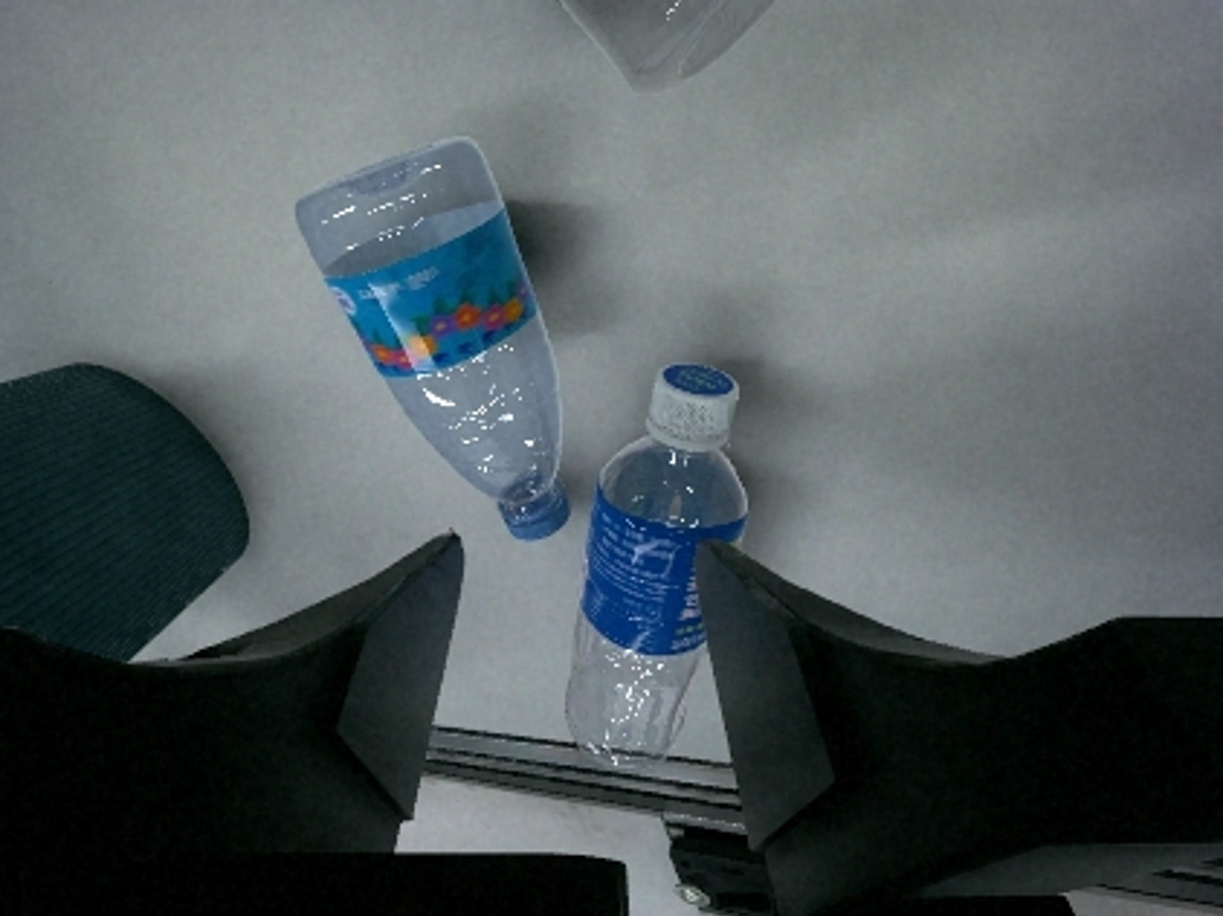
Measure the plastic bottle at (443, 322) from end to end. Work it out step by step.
True span: about 14.9 cm
Opposite edges: (379, 162), (524, 524)
Span in pixels = sqrt((524 - 379)^2 + (524 - 162)^2) = 390 px
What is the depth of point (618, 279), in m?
0.23
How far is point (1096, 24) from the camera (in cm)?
15.3
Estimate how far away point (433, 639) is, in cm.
12.4
